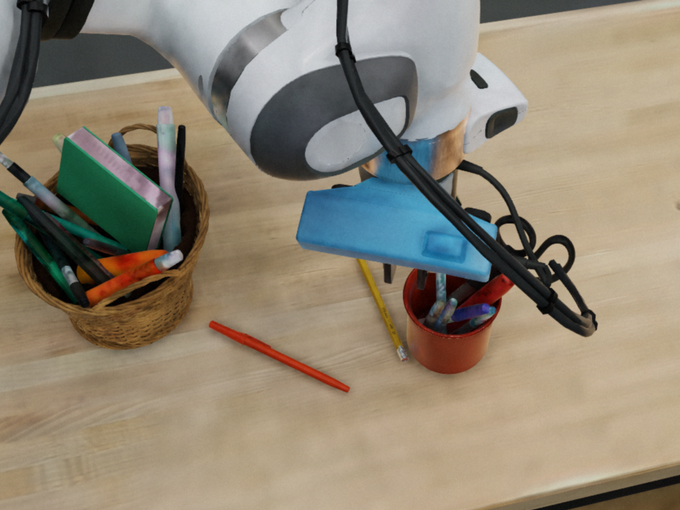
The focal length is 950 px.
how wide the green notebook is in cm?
10.8 cm
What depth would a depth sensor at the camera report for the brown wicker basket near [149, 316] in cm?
84.9 cm
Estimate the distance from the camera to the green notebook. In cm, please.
82.8 cm
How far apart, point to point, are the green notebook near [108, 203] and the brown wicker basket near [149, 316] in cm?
10.5 cm
